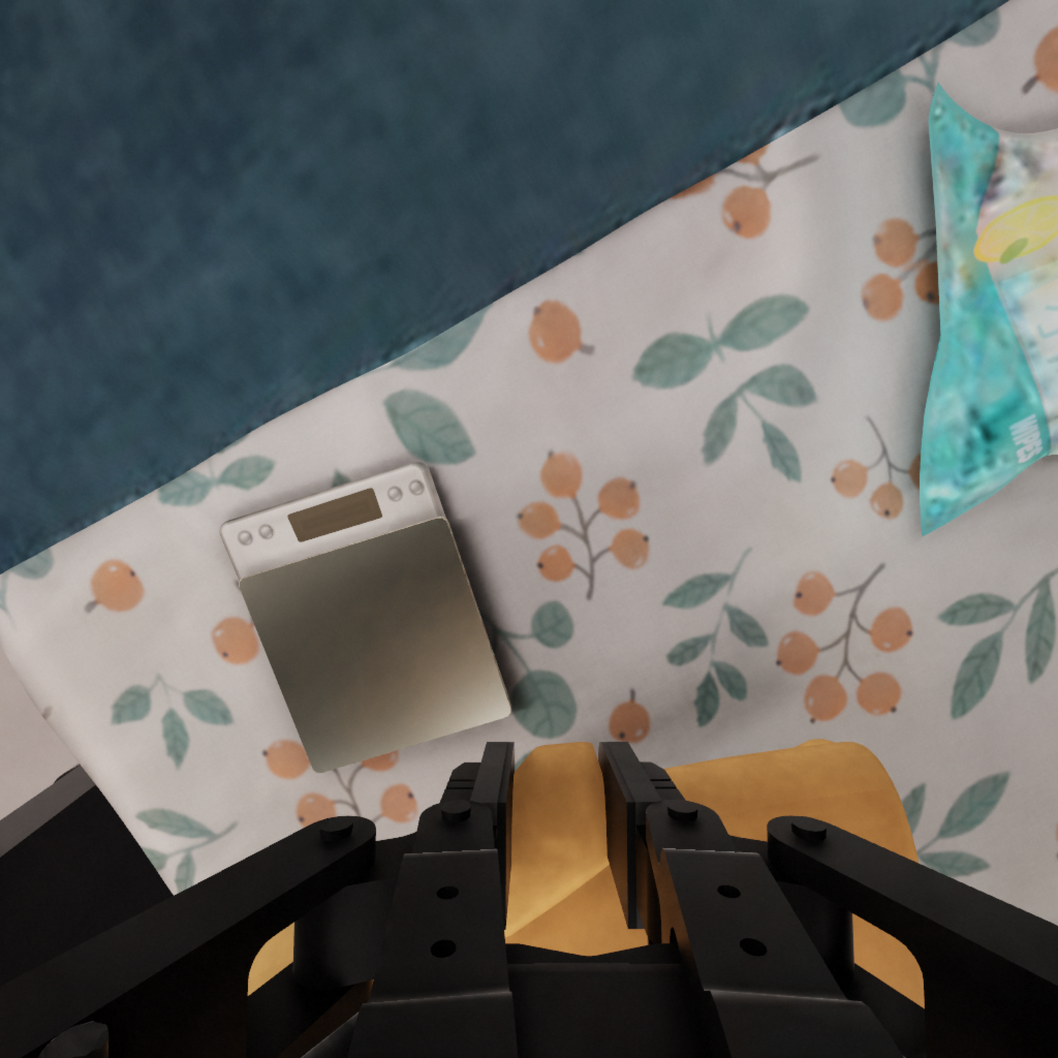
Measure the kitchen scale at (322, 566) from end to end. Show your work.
Real span ≈ 12.4 cm
Opposite edges: (321, 490), (409, 746)
Span in pixels = √((409 − 321)² + (746 − 490)²) = 271 px
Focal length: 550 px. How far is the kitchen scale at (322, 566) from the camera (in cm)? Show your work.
Depth = focal length × real span ÷ span in pixels = 550 × 12.4 ÷ 271 = 25.2 cm
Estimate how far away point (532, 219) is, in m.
0.241
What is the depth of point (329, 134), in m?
0.236
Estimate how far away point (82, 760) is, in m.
0.271
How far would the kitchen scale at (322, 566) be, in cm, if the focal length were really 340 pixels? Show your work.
Depth = focal length × real span ÷ span in pixels = 340 × 12.4 ÷ 271 = 15.6 cm
